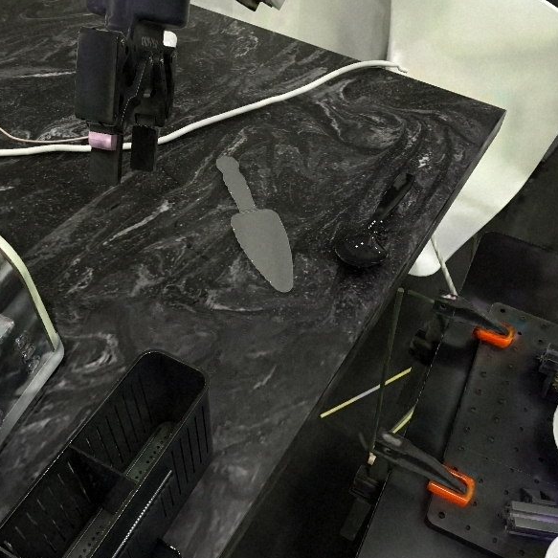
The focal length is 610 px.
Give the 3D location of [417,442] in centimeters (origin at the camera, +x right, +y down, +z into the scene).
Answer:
(14.6, 17.2, 63.7)

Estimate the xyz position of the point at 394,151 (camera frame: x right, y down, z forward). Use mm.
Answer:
(158, -173, 830)

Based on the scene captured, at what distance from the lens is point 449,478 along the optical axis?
1.889 ft

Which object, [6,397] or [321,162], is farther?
[321,162]

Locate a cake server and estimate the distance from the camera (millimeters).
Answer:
(261, 227), 702 millimeters

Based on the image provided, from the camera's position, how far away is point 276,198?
75.1cm

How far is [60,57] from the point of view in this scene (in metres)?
0.942

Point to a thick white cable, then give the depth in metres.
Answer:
(380, 62), 0.961 metres

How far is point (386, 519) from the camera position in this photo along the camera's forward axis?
0.580 meters

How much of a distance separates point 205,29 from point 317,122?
0.314 meters

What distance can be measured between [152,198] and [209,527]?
40.4cm

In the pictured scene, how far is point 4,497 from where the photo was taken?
1.592ft

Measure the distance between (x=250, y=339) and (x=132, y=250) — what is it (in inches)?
7.04

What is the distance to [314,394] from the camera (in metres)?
0.567

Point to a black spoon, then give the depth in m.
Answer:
(359,255), 0.691 m

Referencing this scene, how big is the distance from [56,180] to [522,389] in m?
0.601

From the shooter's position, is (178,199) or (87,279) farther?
(178,199)

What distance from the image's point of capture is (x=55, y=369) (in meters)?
0.568

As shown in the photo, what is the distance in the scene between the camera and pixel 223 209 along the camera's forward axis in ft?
2.401

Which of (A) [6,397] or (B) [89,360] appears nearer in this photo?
(A) [6,397]
